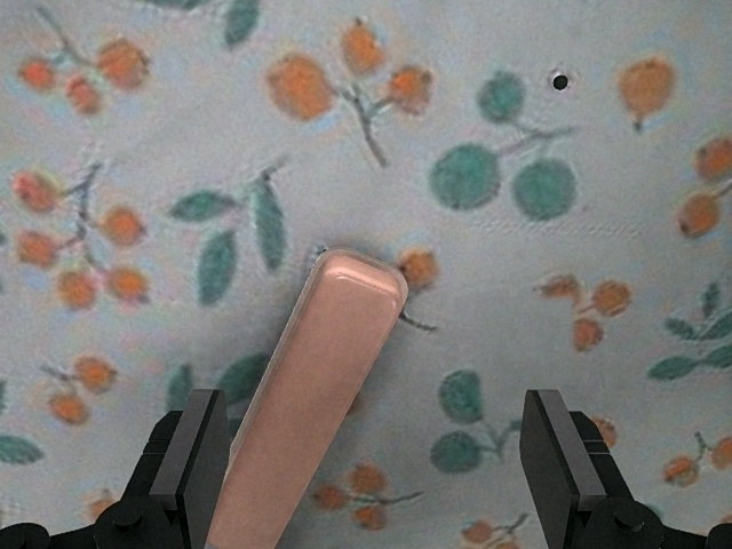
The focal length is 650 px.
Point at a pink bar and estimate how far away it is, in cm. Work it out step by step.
Location: (309, 418)
Opposite edges: (263, 390), (338, 428)
Apparent size = √((338 - 263)² + (428 - 390)²) = 84 px
Real size ≈ 4.4 cm
Depth = focal length × real size / apparent size = 650 × 4.4 / 84 = 34.0 cm
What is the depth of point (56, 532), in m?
0.40
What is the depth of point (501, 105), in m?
0.29
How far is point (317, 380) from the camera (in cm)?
32.5
